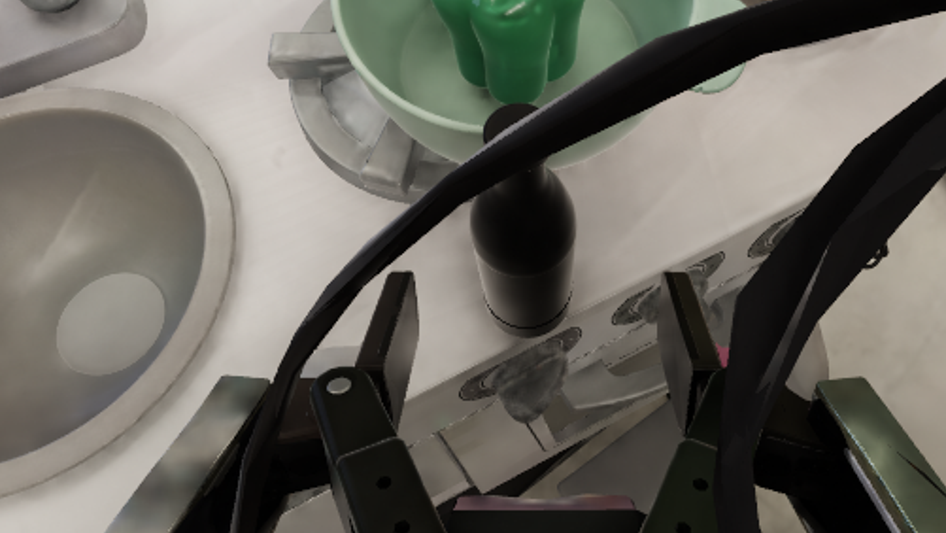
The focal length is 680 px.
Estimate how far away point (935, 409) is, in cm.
112.4
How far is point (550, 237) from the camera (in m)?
0.187
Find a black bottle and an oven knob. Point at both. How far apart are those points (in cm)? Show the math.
Black bottle: at (540, 263), depth: about 19.3 cm
Oven knob: at (525, 392), depth: about 28.4 cm
Difference in the image plane: about 5.8 cm
Depth difference = 28.4 - 19.3 = 9.1 cm
Straight-line distance = sqrt(difference in the image plane^2 + depth difference^2) = sqrt(5.8^2 + 9.1^2) = 10.8 cm
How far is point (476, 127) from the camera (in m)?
0.198
